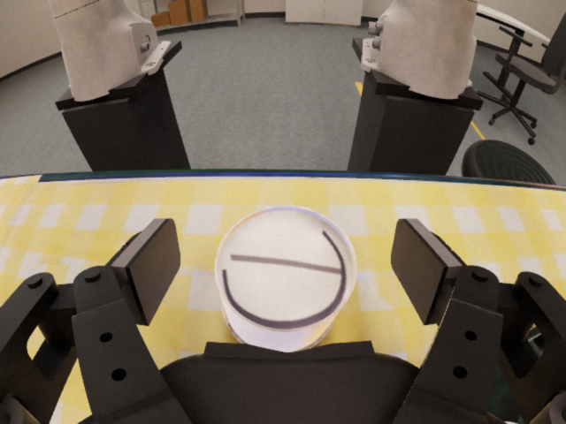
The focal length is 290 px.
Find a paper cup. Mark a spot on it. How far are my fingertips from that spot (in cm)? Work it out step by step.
Where the fingertips would meet: at (285, 234), depth ≈ 11.3 cm
Paper cup: at (303, 282), depth ≈ 10.4 cm
Forward = object depth - fingertip depth = 10.4 - 11.3 = -0.9 cm
Right of the fingertips ≈ 0.7 cm
Down from the fingertips ≈ 1.7 cm
Distance = √(forward² + right² + down²) = √((-0.9)² + 0.7² + 1.7²) = 2.0 cm
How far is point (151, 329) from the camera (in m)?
0.16
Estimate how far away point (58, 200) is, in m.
0.22
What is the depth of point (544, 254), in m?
0.18
